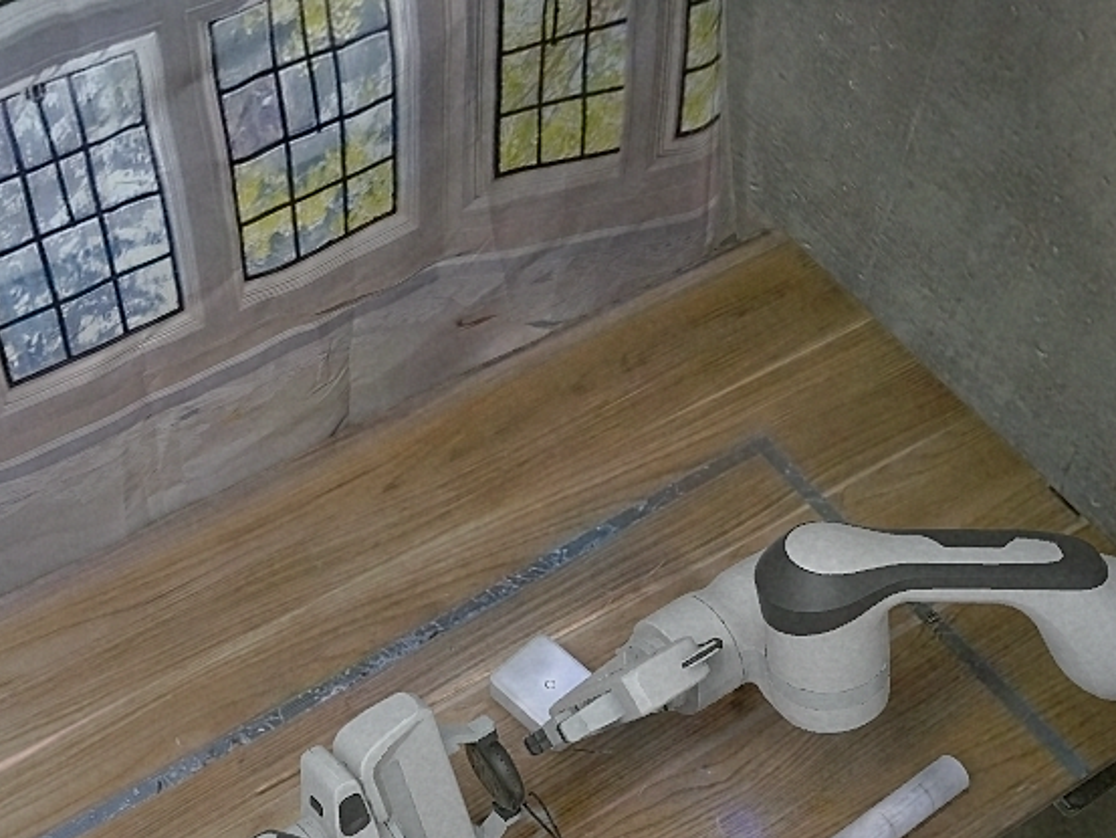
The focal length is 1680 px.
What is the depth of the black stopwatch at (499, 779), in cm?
133.0
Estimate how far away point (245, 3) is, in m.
1.334
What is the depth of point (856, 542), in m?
1.265
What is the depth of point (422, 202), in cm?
161.5
